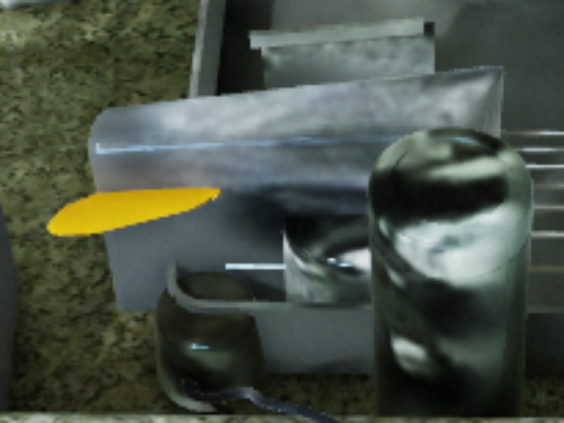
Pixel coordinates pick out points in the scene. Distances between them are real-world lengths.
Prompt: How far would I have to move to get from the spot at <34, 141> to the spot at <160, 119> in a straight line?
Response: 0.8 feet

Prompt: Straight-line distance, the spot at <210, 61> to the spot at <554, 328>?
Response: 1.1 feet

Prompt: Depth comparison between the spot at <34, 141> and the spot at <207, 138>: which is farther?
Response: the spot at <34, 141>

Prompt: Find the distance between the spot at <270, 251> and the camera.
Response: 4.1 feet

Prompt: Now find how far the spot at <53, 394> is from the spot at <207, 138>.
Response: 0.7 feet

